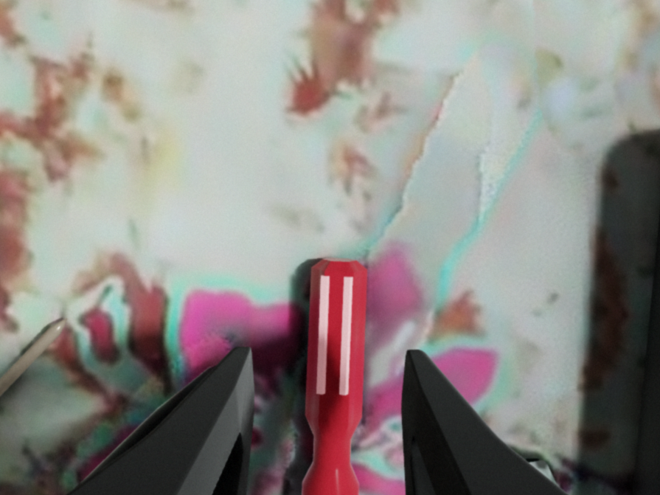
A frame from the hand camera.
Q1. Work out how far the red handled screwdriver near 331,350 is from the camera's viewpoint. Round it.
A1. 14 cm

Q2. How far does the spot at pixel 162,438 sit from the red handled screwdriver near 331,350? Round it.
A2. 6 cm

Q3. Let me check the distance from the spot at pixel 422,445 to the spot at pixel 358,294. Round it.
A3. 5 cm

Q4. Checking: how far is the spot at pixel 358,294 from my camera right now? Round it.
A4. 14 cm

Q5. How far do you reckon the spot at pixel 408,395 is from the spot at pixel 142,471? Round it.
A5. 5 cm

